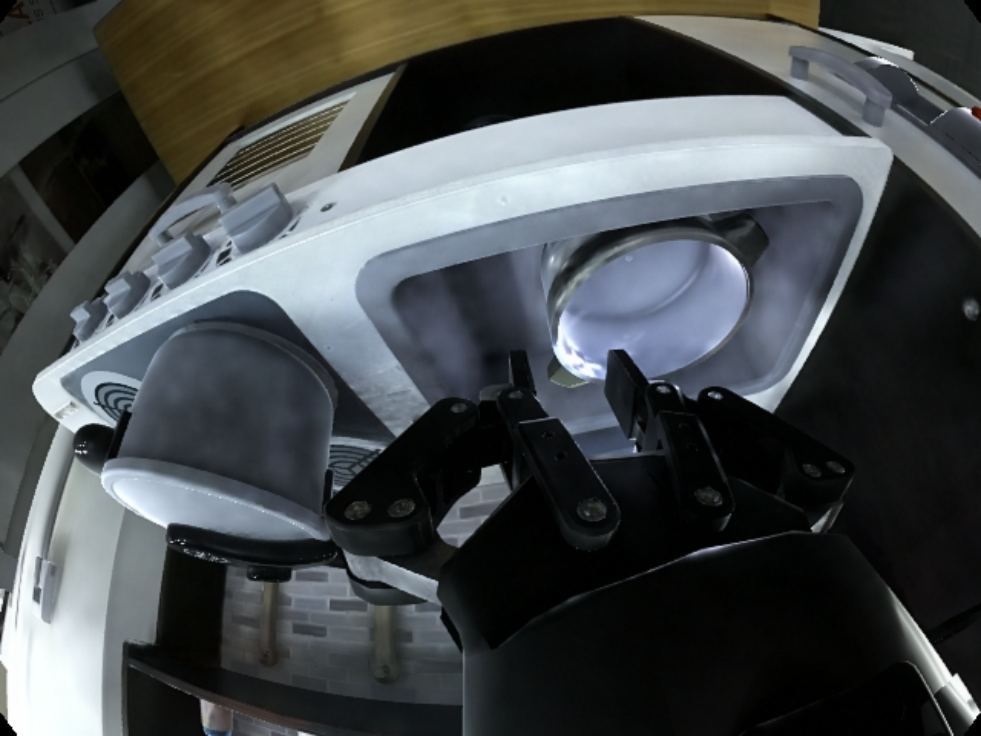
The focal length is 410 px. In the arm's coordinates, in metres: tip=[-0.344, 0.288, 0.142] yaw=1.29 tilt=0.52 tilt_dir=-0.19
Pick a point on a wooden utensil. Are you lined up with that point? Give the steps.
Wooden utensil: at (270, 634)
Where the gripper would land: (531, 229)
Offset right in the image ≈ -0.261 m
Offset up in the image ≈ -0.264 m
Image right, in the arm's axes = (cos(yaw), sin(yaw)) = (cos(1.29), sin(1.29)) = (0.277, 0.961)
Image up, in the arm's axes = (-sin(yaw), cos(yaw)) = (-0.961, 0.277)
Move = offset right × image right + offset up × image up = -0.261 × (0.277, 0.961) + (-0.264) × (-0.961, 0.277) = (0.181, -0.324) m
Goal = tip + move = (-0.344, 0.288) + (0.181, -0.324) = (-0.163, -0.036) m
Distance to move = √(0.181² + (-0.324)²) = 0.371 m
Lined up (within 0.02 m)? 0.371 ≥ 0.02, so no
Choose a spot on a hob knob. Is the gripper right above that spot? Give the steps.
Hob knob: at (272, 218)
Where the gripper would land: (531, 229)
Offset right in the image ≈ -0.140 m
Offset up in the image ≈ 0.038 m
Image right, in the arm's axes = (cos(yaw), sin(yaw)) = (cos(1.29), sin(1.29)) = (0.277, 0.961)
Image up, in the arm's axes = (-sin(yaw), cos(yaw)) = (-0.961, 0.277)
Move = offset right × image right + offset up × image up = -0.140 × (0.277, 0.961) + 0.038 × (-0.961, 0.277) = (-0.075, -0.124) m
Goal = tip + move = (-0.344, 0.288) + (-0.075, -0.124) = (-0.419, 0.164) m
Distance to move = √((-0.075)² + (-0.124)²) = 0.145 m
Lined up (within 0.02 m)? 0.145 ≥ 0.02, so no
